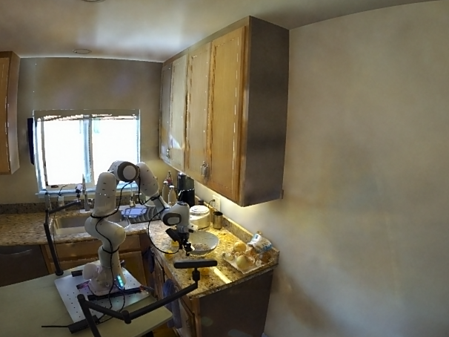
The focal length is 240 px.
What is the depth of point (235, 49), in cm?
124.5
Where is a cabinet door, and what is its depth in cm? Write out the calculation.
Location: (218, 180)
Edge pixels: (221, 193), (228, 33)
Apparent size = √((228 − 221)² + (193 − 33)²) = 160 px
Physical size ≈ 94.3 cm
Depth = focal length × physical size / apparent size = 240 × 94.3 / 160 = 141.4 cm
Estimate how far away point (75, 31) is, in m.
1.200
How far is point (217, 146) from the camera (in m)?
1.440
